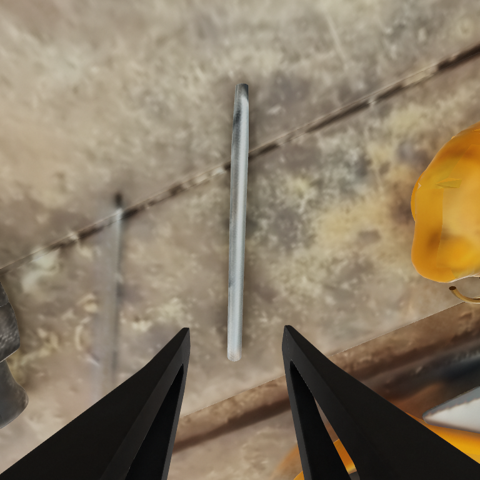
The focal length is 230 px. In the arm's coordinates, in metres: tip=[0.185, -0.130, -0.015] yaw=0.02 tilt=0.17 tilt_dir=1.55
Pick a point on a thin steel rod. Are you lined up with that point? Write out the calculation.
Thin steel rod: at (242, 143)
Where the gripper would land: (235, 317)
Gap right in the image ≈ 0.000 m
Gap up in the image ≈ 0.090 m
Image right, in the arm's axes = (cos(yaw), sin(yaw)) = (cos(0.02), sin(0.02)) = (1.000, 0.020)
Image up, in the arm's axes = (-sin(yaw), cos(yaw)) = (-0.020, 1.000)
Move = gap right × image right + gap up × image up = 0.000 × (1.000, 0.020) + 0.090 × (-0.020, 1.000) = (-0.002, 0.090) m
New position = tip + move = (0.185, -0.130) + (-0.002, 0.090) = (0.183, -0.040) m
Length of the move = √((-0.002)² + 0.090²) = 0.090 m
Lined up (within 0.02 m)? 0.090 ≥ 0.02, so no
